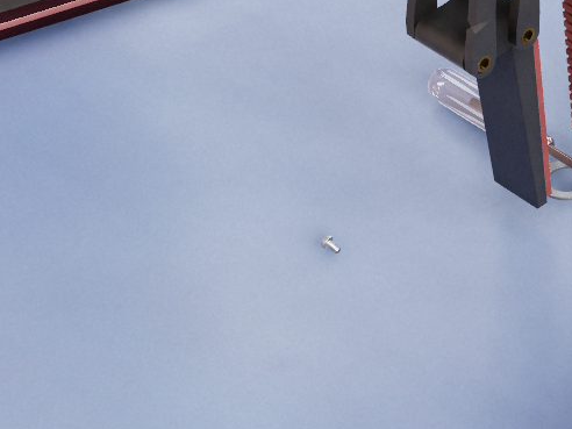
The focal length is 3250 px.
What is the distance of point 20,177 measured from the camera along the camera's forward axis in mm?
1182

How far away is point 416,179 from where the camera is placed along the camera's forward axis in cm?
115.5

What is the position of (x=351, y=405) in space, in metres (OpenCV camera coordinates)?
(0.022, 0.063, 1.073)

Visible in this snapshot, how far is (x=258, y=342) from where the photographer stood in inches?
43.34

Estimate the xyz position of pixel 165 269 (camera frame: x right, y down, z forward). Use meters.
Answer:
(-0.042, 0.019, 1.135)

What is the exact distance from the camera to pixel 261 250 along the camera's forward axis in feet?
3.727

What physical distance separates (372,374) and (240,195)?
0.108 meters

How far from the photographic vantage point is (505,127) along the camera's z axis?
110.5cm

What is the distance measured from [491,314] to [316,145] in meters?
0.113

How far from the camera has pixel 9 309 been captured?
3.701ft

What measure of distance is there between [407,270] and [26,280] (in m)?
0.134

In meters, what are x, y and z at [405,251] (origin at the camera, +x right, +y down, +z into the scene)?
(0.041, 0.013, 1.127)

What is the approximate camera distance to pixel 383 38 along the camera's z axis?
1218 millimetres

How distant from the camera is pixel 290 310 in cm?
111.1

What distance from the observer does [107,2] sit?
1249mm
